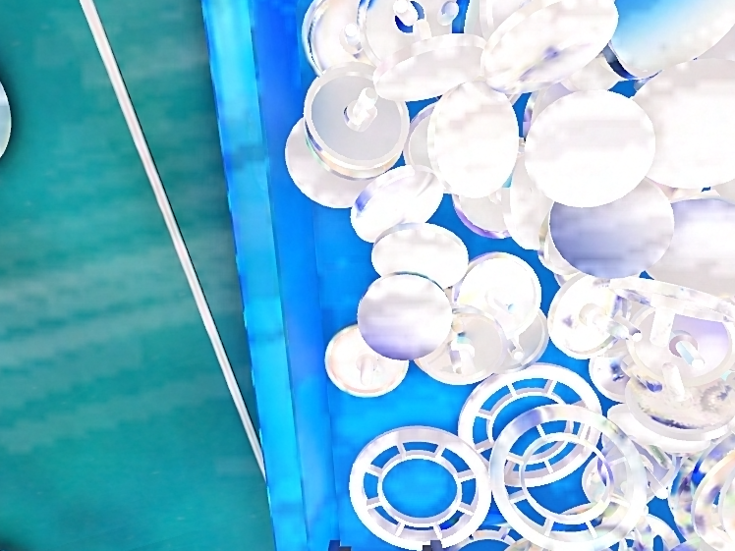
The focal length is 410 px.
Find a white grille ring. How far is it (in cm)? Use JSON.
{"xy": [480, 510], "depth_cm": 16.9}
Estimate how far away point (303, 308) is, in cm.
14.6
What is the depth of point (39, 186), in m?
0.147
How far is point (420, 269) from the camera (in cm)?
13.8
